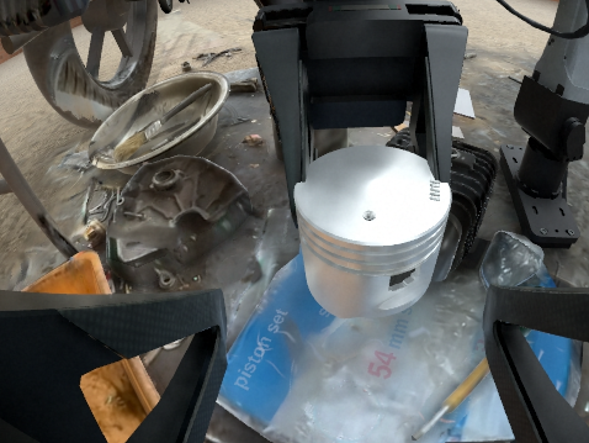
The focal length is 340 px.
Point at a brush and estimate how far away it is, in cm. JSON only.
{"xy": [134, 141], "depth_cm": 51.3}
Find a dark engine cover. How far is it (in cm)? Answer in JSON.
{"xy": [142, 223], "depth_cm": 35.7}
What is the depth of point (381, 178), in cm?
11.3
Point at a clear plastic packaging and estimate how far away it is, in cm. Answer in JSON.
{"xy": [504, 249], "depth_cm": 30.1}
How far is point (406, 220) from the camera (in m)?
0.098
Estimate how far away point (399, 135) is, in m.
0.323
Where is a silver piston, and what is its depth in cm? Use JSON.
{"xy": [351, 263], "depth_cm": 9.9}
